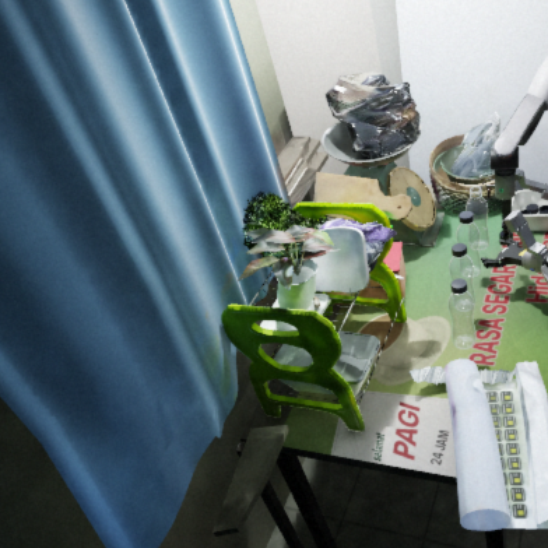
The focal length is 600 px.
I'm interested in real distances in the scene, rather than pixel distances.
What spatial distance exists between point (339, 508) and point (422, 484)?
12.46 inches

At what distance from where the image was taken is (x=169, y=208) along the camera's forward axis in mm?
1221

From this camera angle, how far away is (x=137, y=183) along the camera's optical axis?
1087 mm

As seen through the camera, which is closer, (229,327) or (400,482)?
(229,327)

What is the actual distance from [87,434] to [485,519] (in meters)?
0.811

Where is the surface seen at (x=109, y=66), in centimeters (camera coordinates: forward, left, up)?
(109.2, 27.7, 34.8)

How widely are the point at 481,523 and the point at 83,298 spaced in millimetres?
897

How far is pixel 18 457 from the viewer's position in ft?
3.846

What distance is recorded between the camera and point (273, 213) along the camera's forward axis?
155.9cm

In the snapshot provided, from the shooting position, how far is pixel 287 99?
2.058m

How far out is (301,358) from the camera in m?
1.501

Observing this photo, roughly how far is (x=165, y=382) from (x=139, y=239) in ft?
0.913

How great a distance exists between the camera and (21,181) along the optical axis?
2.887 ft

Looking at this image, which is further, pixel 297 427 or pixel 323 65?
pixel 323 65

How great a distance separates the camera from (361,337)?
1.507 meters

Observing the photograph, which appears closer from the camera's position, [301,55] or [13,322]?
[13,322]

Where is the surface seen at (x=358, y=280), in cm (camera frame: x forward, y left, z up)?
(139.0, -19.7, -1.7)
